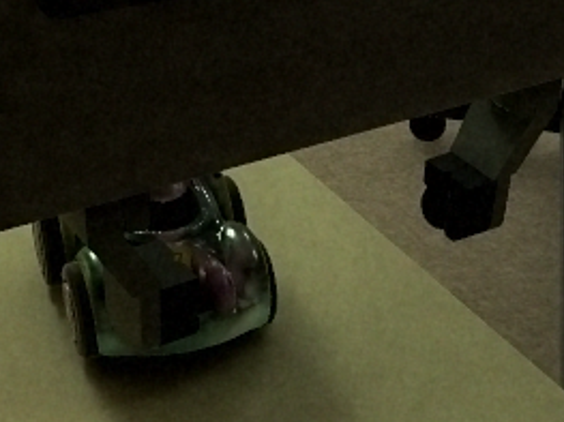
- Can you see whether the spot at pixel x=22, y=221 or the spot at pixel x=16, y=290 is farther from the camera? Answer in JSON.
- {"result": "spot at pixel x=16, y=290"}
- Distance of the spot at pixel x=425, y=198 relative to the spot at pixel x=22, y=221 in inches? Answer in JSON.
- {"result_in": 5.0}
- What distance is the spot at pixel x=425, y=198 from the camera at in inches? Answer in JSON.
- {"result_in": 11.8}
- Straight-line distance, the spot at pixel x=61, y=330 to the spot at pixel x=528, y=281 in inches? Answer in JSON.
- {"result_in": 54.7}
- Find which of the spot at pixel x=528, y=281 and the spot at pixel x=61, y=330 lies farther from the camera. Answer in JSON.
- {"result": "spot at pixel x=528, y=281"}
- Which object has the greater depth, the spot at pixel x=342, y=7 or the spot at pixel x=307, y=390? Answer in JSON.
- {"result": "spot at pixel x=307, y=390"}
